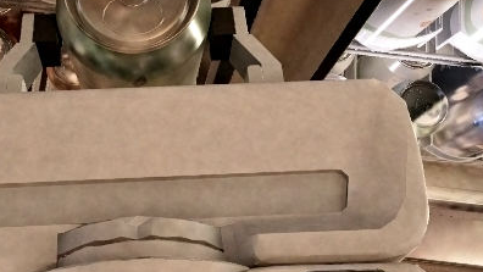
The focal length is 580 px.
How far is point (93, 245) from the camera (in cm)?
17.8
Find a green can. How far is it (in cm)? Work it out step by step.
Position in the image: (138, 34)
Opposite edges: (56, 6), (211, 6)
Apparent size = 211 - 56 = 155 px
True size ≈ 6.3 cm
Depth = focal length × true size / apparent size = 580 × 6.3 / 155 = 23.6 cm
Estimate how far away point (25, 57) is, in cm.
23.6
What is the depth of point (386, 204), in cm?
18.8
